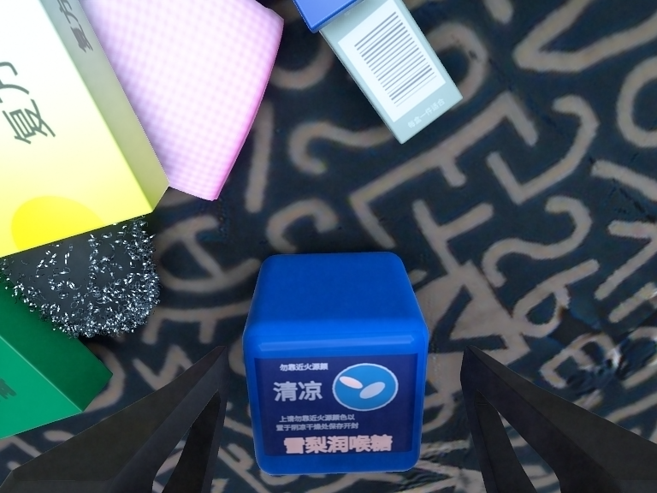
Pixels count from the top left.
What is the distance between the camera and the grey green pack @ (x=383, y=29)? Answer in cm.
The grey green pack @ (x=383, y=29) lies at roughly 12.5 cm from the camera.

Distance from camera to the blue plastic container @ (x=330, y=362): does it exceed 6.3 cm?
yes

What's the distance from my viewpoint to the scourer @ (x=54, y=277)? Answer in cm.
The scourer @ (x=54, y=277) appears at a camera distance of 14.9 cm.

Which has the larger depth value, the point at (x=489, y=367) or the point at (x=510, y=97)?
Of the point at (x=489, y=367) and the point at (x=510, y=97), the one farther from the camera is the point at (x=510, y=97).

